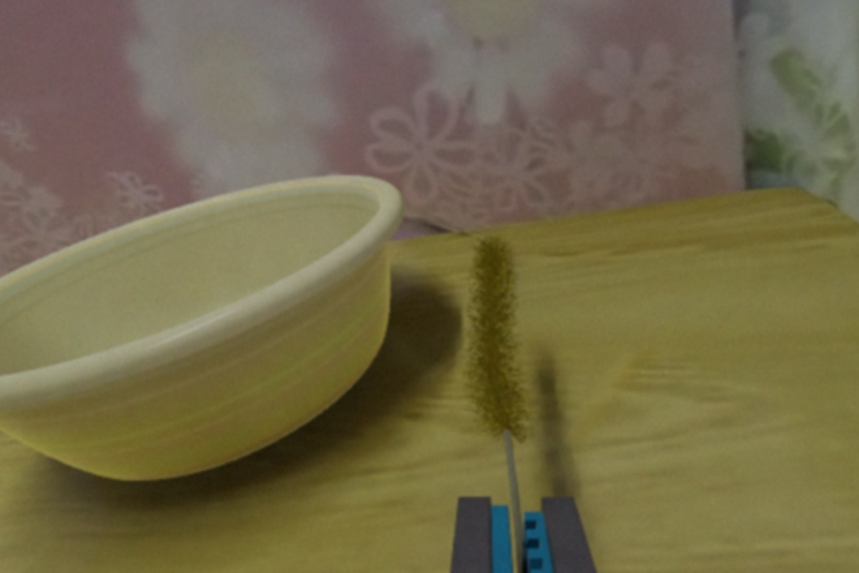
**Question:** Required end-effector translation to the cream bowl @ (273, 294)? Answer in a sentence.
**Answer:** The arm brings its fingertips to the cream bowl by translating the gripper 8.0 centimetres left, 2.2 centimetres up and 9.2 centimetres forward.

